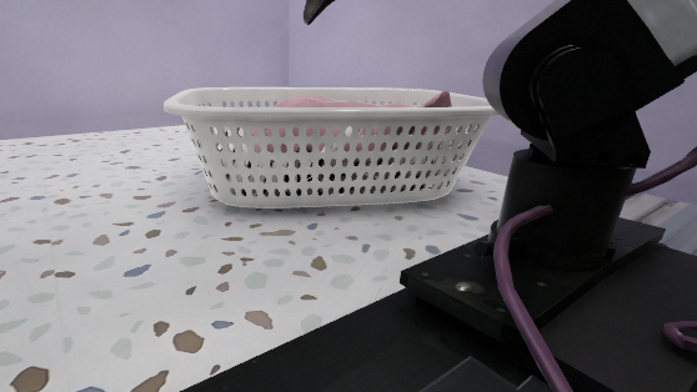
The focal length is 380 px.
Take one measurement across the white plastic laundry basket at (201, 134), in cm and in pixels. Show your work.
Physical size ≈ 29.2 cm
Edges: (193, 147), (474, 147)
Apparent size = 474 - 193 = 281 px
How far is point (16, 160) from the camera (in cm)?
54.3
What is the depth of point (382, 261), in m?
0.287
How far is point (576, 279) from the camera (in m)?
0.207
